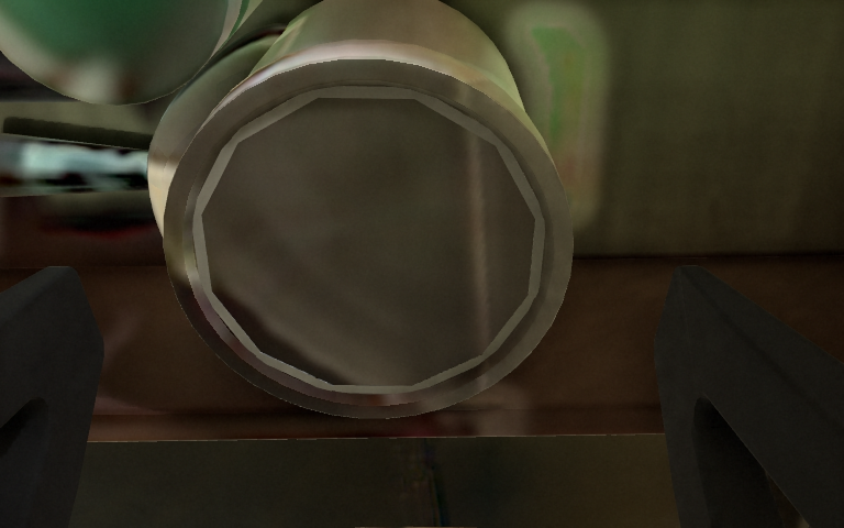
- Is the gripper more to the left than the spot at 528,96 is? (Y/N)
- Y
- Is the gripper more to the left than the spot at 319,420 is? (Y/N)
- N
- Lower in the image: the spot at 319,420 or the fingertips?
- In the image, the spot at 319,420 appears lower than the fingertips.
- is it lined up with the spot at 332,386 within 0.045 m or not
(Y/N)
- Y
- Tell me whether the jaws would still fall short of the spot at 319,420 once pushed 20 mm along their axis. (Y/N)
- N
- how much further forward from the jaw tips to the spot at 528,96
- 5.9 cm forward.
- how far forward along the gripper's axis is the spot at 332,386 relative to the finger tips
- 0.6 cm or so.
